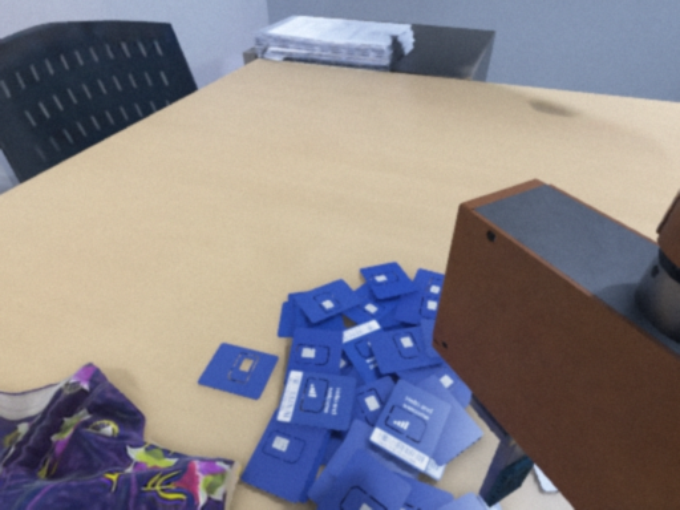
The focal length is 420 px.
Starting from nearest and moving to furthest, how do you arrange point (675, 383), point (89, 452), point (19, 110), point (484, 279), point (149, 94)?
point (675, 383) → point (484, 279) → point (89, 452) → point (19, 110) → point (149, 94)

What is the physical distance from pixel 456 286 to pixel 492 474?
11.4 cm

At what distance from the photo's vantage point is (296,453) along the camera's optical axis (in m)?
0.30

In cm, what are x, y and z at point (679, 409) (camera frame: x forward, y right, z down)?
(11.2, 9.0, 4.1)

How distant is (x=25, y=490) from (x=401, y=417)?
24.5cm

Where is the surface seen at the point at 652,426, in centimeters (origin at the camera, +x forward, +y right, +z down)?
(12.0, 8.9, 4.9)

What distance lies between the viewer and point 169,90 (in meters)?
1.02

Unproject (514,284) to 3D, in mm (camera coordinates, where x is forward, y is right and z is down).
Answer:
(152, 63, 11)

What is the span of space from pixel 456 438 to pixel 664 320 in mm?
223

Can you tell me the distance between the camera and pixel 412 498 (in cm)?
27.7

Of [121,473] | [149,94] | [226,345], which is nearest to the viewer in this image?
[121,473]

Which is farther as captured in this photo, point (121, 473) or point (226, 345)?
point (226, 345)

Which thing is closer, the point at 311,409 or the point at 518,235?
the point at 518,235

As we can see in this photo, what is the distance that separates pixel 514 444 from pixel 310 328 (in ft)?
0.68

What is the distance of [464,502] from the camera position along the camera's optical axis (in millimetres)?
274

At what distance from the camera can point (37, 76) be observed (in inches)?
31.89

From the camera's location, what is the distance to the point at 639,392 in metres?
0.12

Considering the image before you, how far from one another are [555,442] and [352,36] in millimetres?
1024

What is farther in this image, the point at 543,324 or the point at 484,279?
the point at 484,279

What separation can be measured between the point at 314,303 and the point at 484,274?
257 millimetres

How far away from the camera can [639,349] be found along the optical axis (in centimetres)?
11.6

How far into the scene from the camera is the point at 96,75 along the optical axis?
0.89 meters

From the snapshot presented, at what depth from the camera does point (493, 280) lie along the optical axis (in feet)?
0.53
